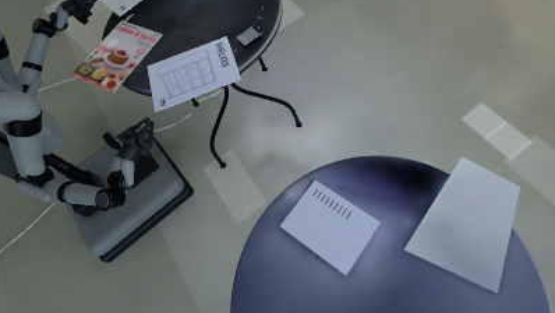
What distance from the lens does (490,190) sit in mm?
854

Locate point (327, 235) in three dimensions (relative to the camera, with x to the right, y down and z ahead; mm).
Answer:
(126, 190, 896)

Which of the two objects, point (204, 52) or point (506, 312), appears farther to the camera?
point (204, 52)

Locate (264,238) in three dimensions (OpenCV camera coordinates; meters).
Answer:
(-0.028, 0.204, 0.943)

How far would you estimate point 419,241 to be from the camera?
847 mm

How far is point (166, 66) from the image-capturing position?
1.268 metres

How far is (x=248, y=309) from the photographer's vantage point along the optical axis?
0.882m

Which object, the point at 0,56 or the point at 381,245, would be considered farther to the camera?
the point at 0,56

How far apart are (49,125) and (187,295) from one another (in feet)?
2.897

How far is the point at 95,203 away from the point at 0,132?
40.6cm

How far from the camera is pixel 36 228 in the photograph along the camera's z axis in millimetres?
1976

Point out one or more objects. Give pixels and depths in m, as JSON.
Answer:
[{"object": "paper", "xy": [466, 207], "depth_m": 0.852}, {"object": "white shelf booklet", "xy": [198, 70], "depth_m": 1.228}]

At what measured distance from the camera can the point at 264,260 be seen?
3.018 ft

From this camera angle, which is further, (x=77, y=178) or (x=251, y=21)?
(x=77, y=178)

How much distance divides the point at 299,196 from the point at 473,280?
448 mm

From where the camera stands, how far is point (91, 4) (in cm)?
144.2

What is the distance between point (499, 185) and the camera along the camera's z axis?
2.802ft

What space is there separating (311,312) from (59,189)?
0.839m
